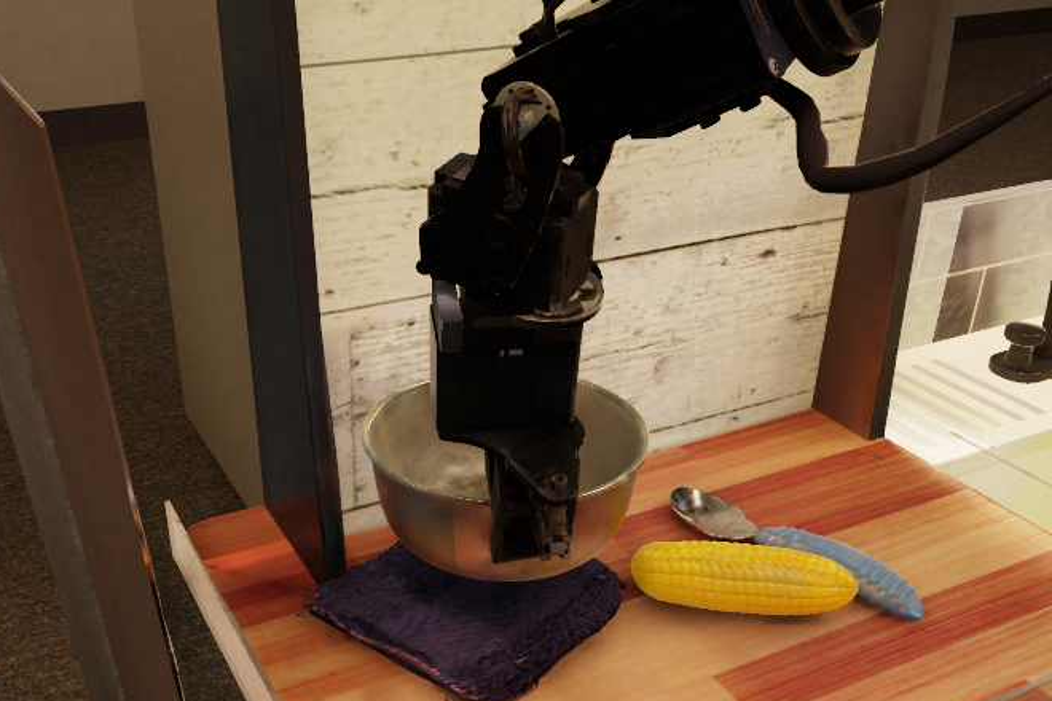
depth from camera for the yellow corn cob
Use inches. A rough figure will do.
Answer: Around 19 in
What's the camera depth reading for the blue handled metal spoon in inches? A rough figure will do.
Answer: Around 20 in
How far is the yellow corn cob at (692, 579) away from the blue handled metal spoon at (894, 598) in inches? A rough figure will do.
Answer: Around 4 in
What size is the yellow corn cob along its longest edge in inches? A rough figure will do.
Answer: Around 4 in
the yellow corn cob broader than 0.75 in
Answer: Yes
